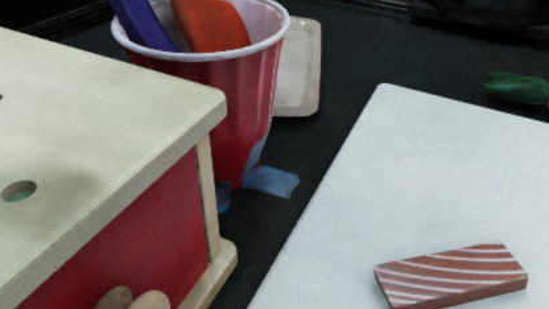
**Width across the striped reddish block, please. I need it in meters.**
About 0.027 meters across.

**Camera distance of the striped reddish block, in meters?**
Somewhere near 0.217 meters.

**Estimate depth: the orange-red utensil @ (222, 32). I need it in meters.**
Depth: 0.271 meters.

